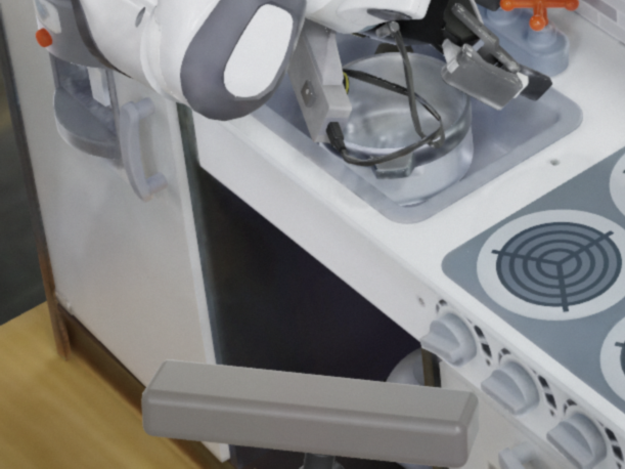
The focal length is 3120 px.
Prompt: Before I pick it up, is the hob knob seen at [505, 379] wider than 0.3 feet?
Response: No.

Prompt: Compute the depth of the orange cross-shaped tap handle seen at [539, 10] in camera coordinates. Tell me briefly.
Response: About 7.8 feet.

Prompt: How far is the hob knob seen at [505, 379] from the orange cross-shaped tap handle seen at [539, 10]? Answer in a sentence.
Response: I'd say 1.0 feet.

